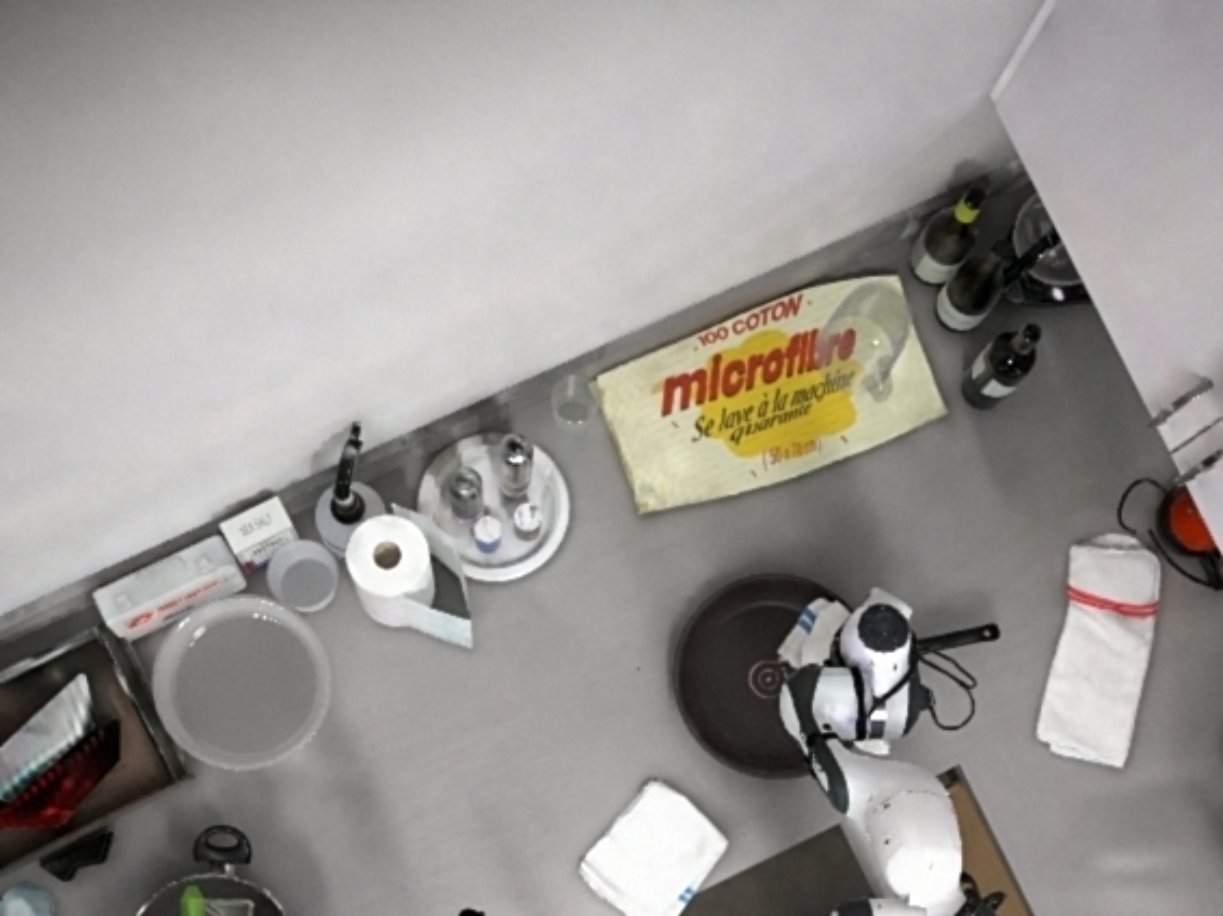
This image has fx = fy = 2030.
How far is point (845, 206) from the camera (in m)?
2.942
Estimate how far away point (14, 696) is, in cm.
295.7
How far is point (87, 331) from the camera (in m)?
2.040
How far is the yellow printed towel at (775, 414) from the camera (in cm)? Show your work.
True size ≈ 26.4 cm
Opposite edges: (739, 315), (797, 474)
Size in the image = √((797 - 739)² + (474 - 315)²) = 169 px
Distance = focal length · true size / size in the image = 2030 · 26.4 / 169 = 317.1 cm
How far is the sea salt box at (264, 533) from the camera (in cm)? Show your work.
True size ≈ 9.5 cm
Opposite edges: (231, 550), (291, 520)
Size in the image = √((291 - 231)² + (550 - 520)²) = 67 px
Distance = focal length · true size / size in the image = 2030 · 9.5 / 67 = 287.8 cm
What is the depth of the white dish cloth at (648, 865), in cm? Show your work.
True size ≈ 19.2 cm
Opposite edges: (616, 907), (695, 806)
Size in the image = √((695 - 616)² + (907 - 806)²) = 128 px
Distance = focal length · true size / size in the image = 2030 · 19.2 / 128 = 304.5 cm
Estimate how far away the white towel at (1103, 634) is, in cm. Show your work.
True size ≈ 36.1 cm
Opposite edges: (1080, 757), (1122, 536)
Size in the image = √((1122 - 1080)² + (757 - 536)²) = 225 px
Distance = focal length · true size / size in the image = 2030 · 36.1 / 225 = 325.7 cm
